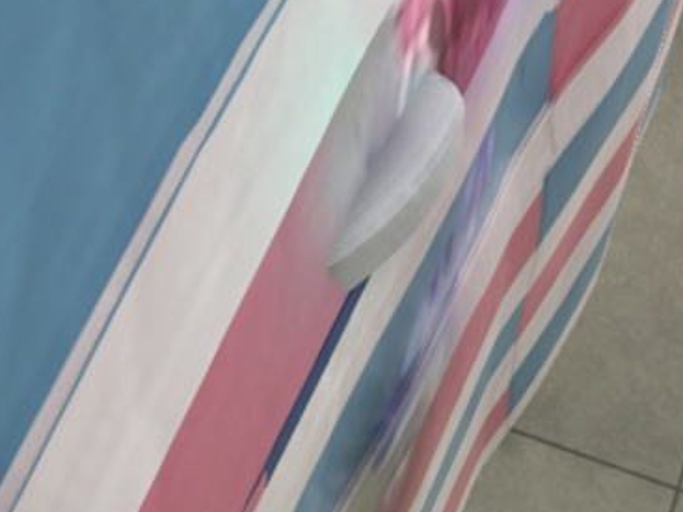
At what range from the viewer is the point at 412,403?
46.8 cm

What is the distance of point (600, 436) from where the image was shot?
103.6 centimetres

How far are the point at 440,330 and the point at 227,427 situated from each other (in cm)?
21.8

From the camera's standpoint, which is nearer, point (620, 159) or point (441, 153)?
point (441, 153)

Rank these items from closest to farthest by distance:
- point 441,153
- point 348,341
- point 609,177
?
point 441,153 → point 348,341 → point 609,177

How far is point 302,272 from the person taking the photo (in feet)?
0.93

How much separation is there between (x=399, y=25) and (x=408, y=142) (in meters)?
0.04

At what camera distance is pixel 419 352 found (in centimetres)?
45.3

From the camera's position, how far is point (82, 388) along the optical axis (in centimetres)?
17.9

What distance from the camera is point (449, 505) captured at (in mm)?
760

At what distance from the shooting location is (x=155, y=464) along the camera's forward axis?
216 millimetres

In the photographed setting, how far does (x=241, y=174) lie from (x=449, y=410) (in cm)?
36.5

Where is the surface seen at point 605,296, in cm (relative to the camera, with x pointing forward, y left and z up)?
(111.4, -27.8, -4.2)

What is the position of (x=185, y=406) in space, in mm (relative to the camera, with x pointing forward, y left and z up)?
(223, 32, -31)

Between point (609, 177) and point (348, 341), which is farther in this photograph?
point (609, 177)

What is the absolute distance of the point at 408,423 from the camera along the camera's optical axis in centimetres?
47.0

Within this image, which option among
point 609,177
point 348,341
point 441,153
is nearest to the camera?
point 441,153

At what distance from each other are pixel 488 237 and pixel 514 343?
24.7 centimetres

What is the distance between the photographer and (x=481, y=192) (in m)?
0.46

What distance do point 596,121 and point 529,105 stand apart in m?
0.13

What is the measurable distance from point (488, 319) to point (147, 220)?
0.41 meters

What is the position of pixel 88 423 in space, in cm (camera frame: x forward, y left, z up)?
(18.9, 4.3, -2.9)
